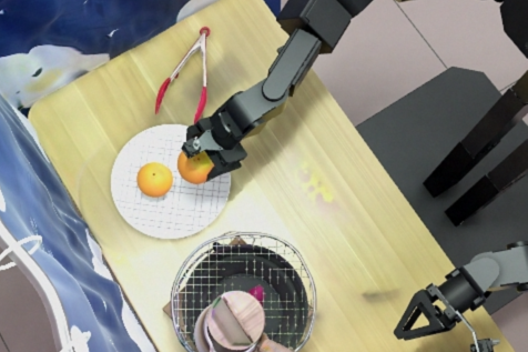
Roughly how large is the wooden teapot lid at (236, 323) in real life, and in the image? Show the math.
Real size ~ 9.8 cm
Endpoints: (236, 291), (236, 350)
Apparent size = 350 - 291 = 59 px
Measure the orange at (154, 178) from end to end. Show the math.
Real size ~ 7.5 cm
Endpoints: (142, 166), (167, 192)
Apparent size = sqrt((167 - 142)**2 + (192 - 166)**2) = 36 px
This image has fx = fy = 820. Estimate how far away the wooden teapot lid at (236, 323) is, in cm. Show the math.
Distance = focal length * real size / apparent size = 820 * 9.8 / 59 = 136.2 cm
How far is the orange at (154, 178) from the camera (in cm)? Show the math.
Distance = focal length * real size / apparent size = 820 * 7.5 / 36 = 170.8 cm
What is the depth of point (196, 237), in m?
1.723
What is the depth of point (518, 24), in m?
1.236
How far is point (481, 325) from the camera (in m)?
1.643
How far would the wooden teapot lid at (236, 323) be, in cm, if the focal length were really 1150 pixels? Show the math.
Distance = focal length * real size / apparent size = 1150 * 9.8 / 59 = 191.0 cm
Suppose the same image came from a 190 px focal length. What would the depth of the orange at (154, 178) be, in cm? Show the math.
Distance = focal length * real size / apparent size = 190 * 7.5 / 36 = 39.6 cm
